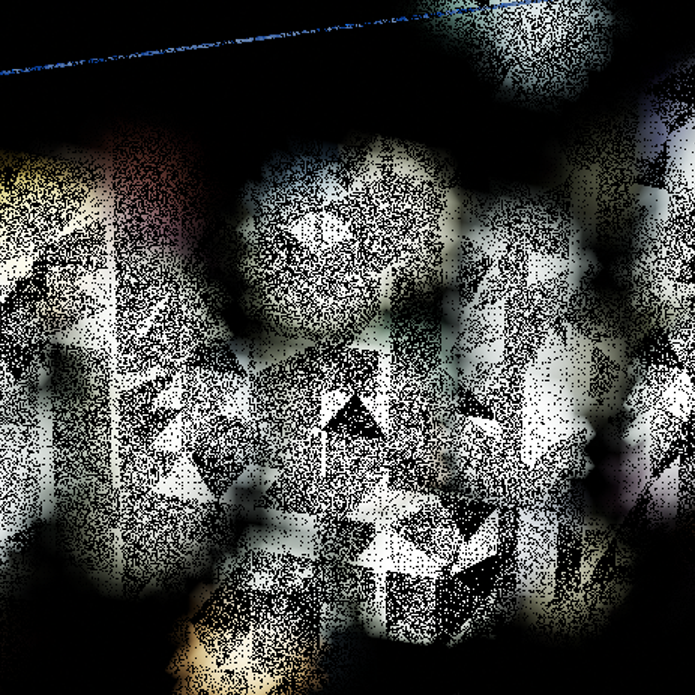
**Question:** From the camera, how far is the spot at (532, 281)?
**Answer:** 4.06 metres

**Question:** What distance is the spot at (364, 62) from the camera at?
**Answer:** 3.87 metres

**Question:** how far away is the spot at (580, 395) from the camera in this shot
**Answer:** 4.15 metres

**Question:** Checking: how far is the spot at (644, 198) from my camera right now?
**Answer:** 4.06 metres

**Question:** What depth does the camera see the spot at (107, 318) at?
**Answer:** 3.92 metres

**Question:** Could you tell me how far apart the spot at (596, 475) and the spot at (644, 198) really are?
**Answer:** 0.33 metres

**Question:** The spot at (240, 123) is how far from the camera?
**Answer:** 3.86 metres

